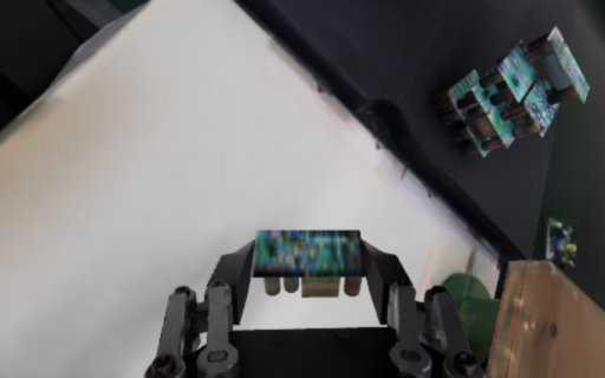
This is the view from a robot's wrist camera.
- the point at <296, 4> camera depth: 0.278 m
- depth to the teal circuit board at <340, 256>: 0.189 m
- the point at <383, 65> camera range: 0.315 m
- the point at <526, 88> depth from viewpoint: 0.287 m
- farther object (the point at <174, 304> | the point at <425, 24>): the point at <425, 24>
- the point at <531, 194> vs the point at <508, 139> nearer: the point at <508, 139>
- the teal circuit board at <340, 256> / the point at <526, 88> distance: 0.226 m
